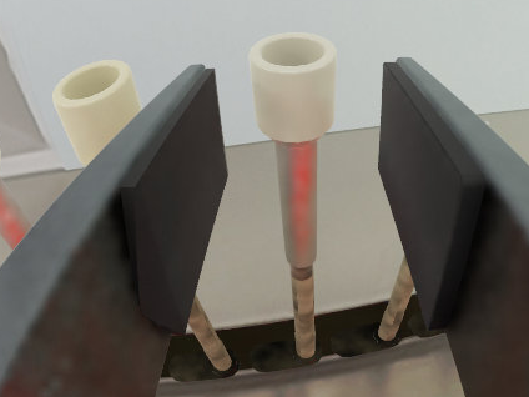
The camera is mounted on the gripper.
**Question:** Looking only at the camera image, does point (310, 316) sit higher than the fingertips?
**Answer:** no

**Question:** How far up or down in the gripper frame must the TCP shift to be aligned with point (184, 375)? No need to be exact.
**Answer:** 18 centimetres down

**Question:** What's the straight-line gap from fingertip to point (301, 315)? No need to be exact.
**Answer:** 12 centimetres

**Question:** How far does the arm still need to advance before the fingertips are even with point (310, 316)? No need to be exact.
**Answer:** 4 centimetres

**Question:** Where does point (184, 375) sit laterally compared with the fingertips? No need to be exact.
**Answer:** 7 centimetres left

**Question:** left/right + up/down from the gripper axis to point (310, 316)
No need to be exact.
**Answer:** 0 centimetres right and 12 centimetres down

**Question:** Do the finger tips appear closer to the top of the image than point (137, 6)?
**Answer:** no

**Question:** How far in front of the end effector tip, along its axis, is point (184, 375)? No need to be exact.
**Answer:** 4 centimetres

